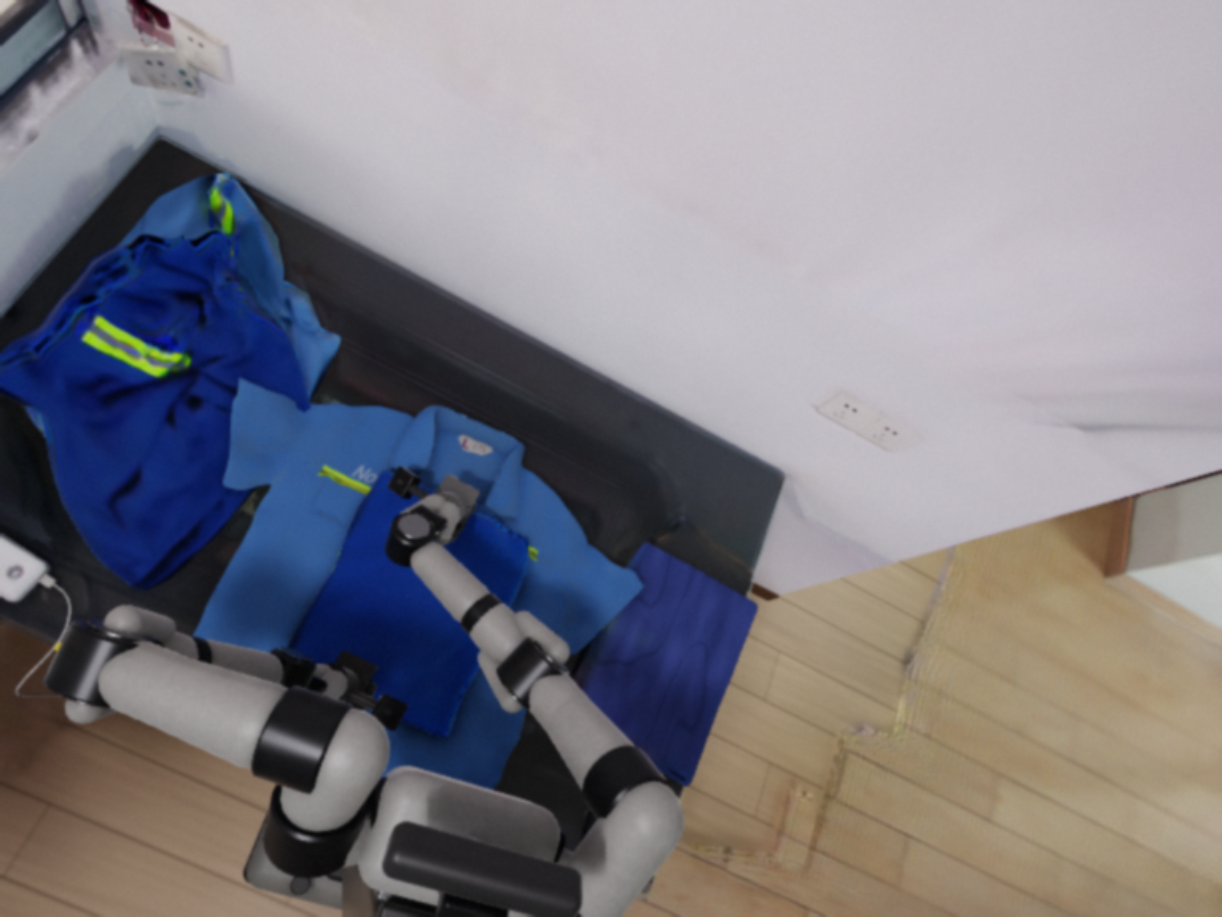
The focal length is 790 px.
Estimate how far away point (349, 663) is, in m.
1.219
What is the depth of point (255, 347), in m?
1.360
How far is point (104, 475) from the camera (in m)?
1.259
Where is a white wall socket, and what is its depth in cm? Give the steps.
Position in the image: (217, 62)
Edge pixels: (121, 39), (228, 57)
Apparent size = √((228 - 121)² + (57 - 39)²) = 109 px
True size ≈ 16.9 cm
Distance from the camera = focal length × true size / apparent size = 790 × 16.9 / 109 = 122.5 cm
